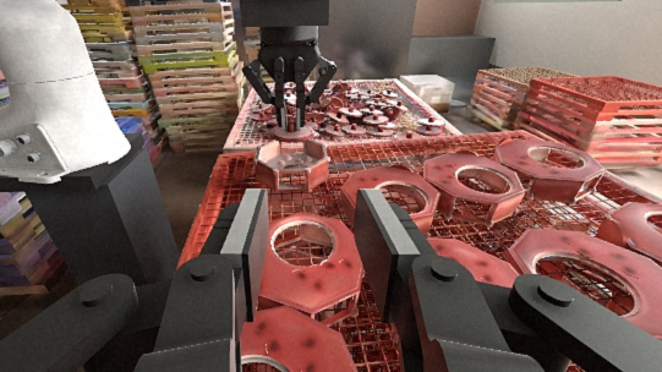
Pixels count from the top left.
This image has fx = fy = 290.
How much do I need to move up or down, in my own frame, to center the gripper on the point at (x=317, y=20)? Up 0.084 m.
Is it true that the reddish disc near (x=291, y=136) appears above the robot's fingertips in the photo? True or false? True.
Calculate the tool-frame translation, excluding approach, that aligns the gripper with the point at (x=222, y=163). Left 0.143 m and down 0.137 m.
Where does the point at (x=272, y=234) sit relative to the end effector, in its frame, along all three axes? Left 0.032 m, down 0.127 m and forward 0.170 m.
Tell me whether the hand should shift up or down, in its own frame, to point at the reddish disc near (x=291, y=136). Down.
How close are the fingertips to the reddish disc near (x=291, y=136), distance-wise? About 0.330 m.
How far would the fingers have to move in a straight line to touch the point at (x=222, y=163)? About 0.449 m.
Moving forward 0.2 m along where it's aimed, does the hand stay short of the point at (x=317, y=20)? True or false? True.
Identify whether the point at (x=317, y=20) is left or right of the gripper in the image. Right.
